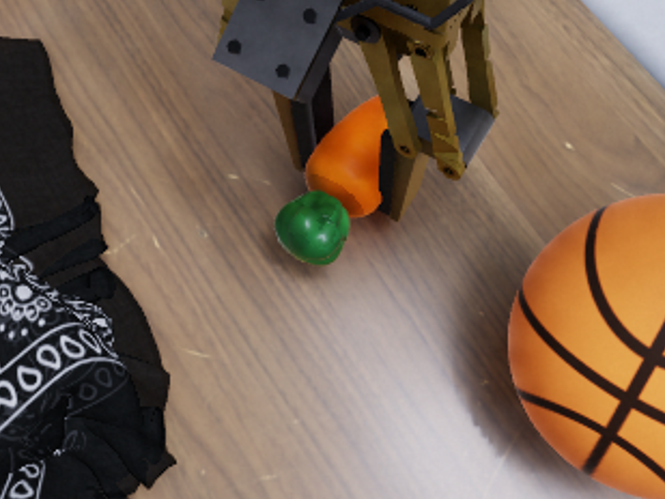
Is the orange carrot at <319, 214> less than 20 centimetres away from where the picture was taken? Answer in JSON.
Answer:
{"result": false}
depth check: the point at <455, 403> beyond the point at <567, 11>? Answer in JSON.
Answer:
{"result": false}
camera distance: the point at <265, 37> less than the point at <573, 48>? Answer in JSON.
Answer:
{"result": true}
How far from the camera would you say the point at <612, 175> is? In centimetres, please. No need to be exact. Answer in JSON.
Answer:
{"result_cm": 36}
